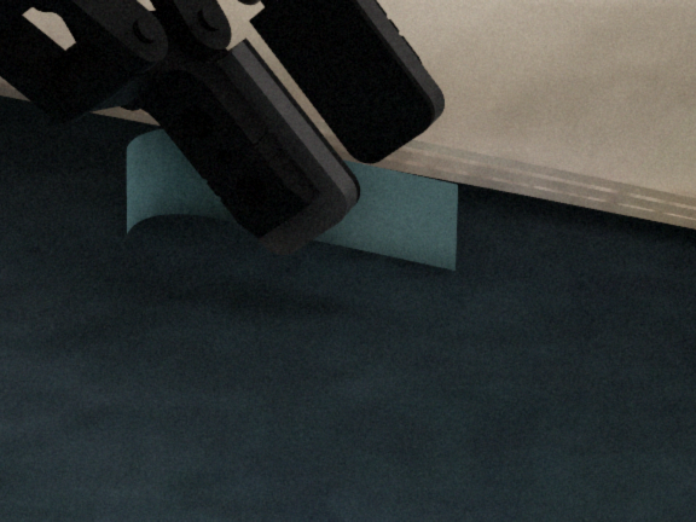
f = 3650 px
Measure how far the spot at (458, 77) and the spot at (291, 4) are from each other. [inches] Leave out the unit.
2.4

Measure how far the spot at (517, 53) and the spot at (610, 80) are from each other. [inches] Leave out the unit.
0.9

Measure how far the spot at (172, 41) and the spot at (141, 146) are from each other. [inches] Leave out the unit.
2.0

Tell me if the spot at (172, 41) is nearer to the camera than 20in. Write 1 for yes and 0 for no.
0

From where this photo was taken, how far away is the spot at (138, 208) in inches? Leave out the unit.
28.3

